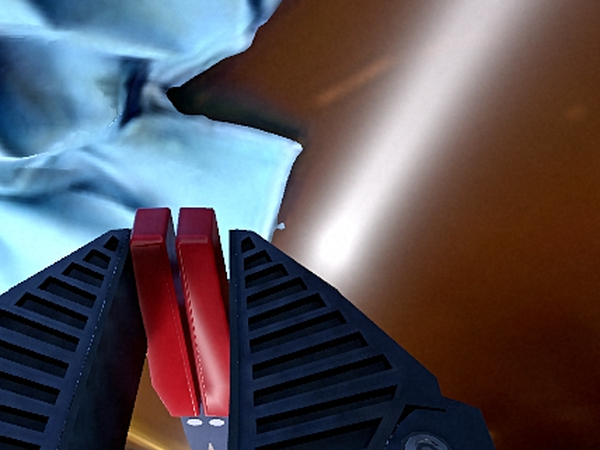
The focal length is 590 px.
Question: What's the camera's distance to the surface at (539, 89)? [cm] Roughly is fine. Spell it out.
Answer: Twenty-one centimetres

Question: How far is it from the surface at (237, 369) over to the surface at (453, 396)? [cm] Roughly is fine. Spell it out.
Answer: Twenty-eight centimetres

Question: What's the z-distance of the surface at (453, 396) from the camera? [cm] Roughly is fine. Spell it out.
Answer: Thirty-three centimetres

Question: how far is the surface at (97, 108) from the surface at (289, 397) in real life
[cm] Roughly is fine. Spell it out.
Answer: Sixteen centimetres

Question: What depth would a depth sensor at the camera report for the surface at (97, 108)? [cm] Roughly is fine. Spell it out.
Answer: Twenty centimetres

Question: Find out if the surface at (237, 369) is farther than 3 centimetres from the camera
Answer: Yes

